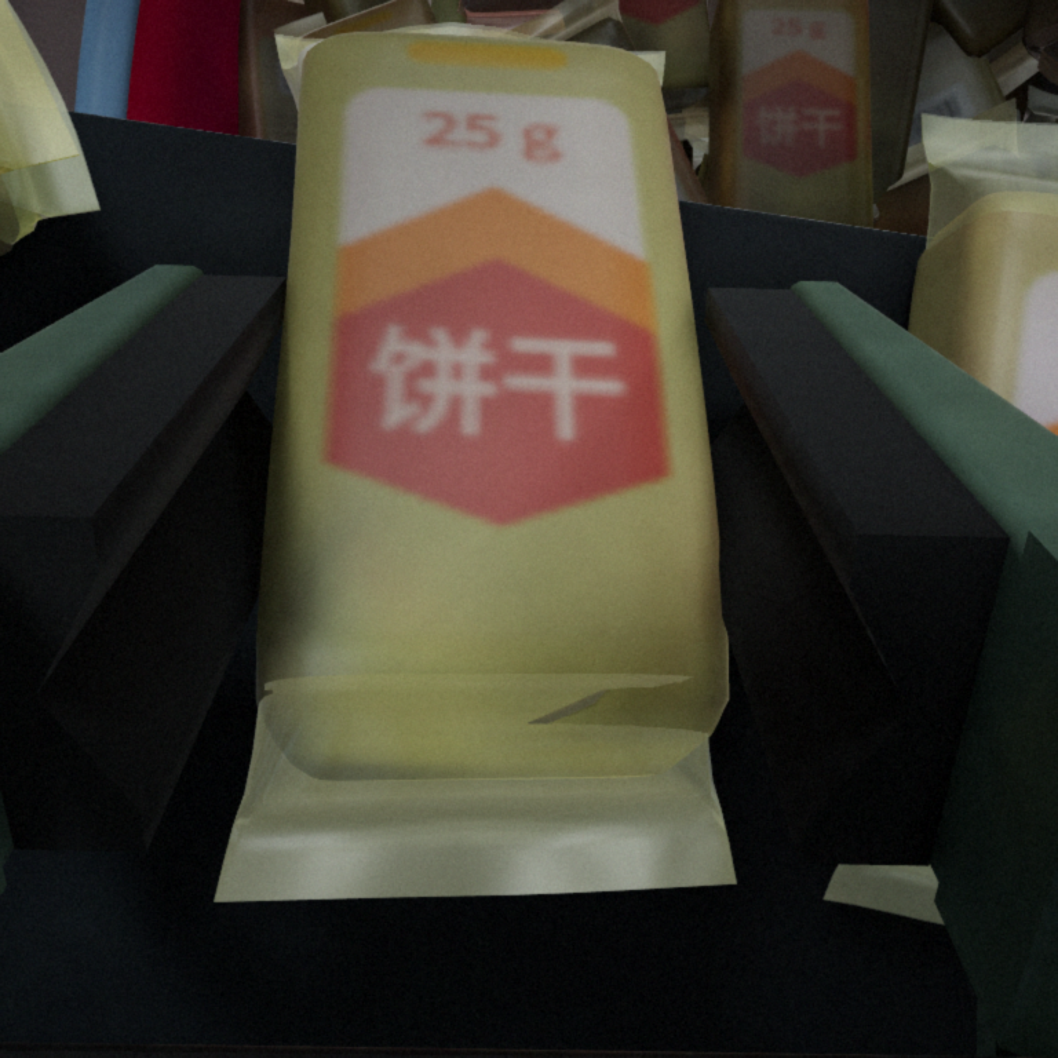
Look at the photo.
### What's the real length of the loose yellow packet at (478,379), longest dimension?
That's around 7.9 centimeters.

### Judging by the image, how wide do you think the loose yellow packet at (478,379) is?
About 3.6 centimeters across.

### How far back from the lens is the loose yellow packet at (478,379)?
Its depth is about 9.1 centimeters.

